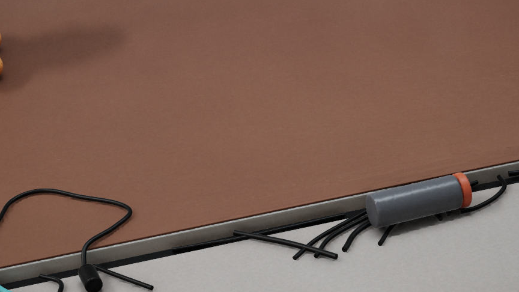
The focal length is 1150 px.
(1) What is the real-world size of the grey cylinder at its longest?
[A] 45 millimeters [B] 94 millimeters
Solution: B
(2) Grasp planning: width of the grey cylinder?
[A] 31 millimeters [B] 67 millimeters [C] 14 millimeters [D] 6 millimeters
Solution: A
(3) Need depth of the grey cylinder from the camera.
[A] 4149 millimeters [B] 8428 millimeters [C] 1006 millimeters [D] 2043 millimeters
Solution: C
